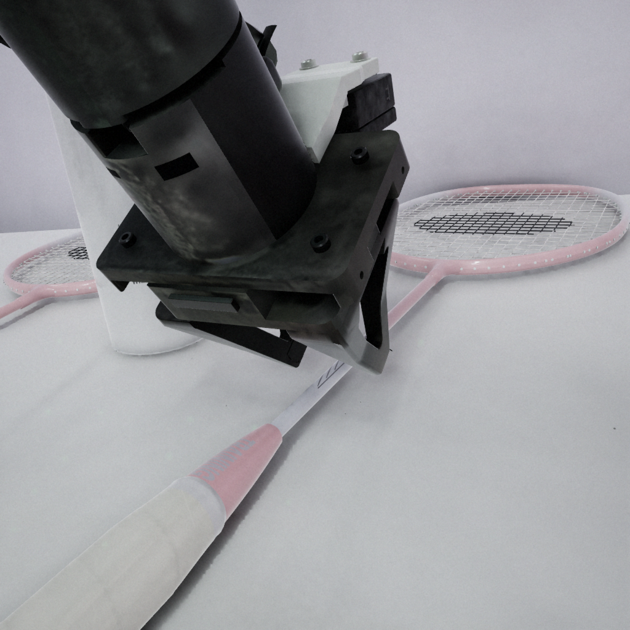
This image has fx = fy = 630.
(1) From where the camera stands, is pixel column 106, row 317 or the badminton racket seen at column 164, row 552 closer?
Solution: the badminton racket seen at column 164, row 552
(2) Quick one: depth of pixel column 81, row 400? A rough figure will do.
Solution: around 12 inches
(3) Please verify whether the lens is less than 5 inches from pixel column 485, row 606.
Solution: no
